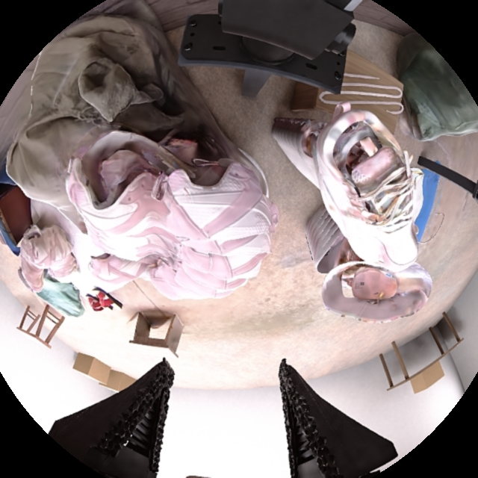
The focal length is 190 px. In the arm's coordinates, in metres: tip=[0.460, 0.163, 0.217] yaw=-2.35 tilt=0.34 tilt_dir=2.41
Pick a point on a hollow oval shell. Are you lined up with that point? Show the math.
Hollow oval shell: at (404, 282)
Spot straight below the gripper: (229, 237)
Offset right in the picture ~ 0.376 m
Offset up in the picture ~ -0.133 m
Picture right, in the arm's axes = (cos(yaw), sin(yaw)) = (cos(-2.35), sin(-2.35)) = (-0.703, -0.711)
Picture up, in the arm's axes = (-sin(yaw), cos(yaw)) = (0.711, -0.703)
Move = offset right * picture right + offset up * picture up = 0.376 * (-0.703, -0.711) + (-0.133) * (0.711, -0.703) = (-0.359, -0.174) m
Goal = tip + move = (0.460, 0.163) + (-0.359, -0.174) = (0.101, -0.011) m
Distance to move = sqrt((-0.359)**2 + (-0.174)**2) = 0.399 m
Lined up (within 0.02 m)? 0.399 >= 0.02, so no
